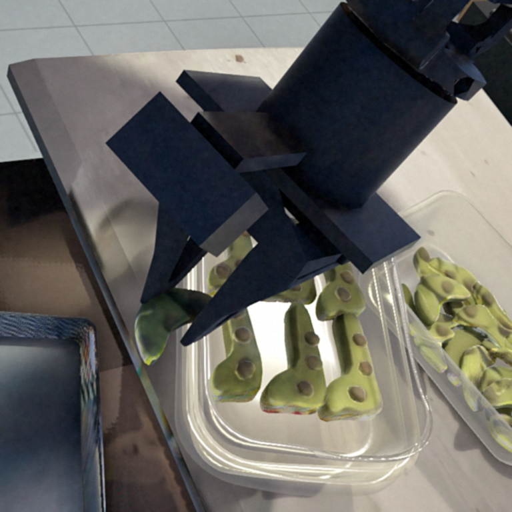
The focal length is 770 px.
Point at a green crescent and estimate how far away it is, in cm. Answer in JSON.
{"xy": [161, 320], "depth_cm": 34.4}
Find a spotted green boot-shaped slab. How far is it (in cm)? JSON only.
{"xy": [302, 361], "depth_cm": 41.6}
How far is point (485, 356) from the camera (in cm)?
51.4
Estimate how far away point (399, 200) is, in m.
0.601
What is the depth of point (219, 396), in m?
0.385
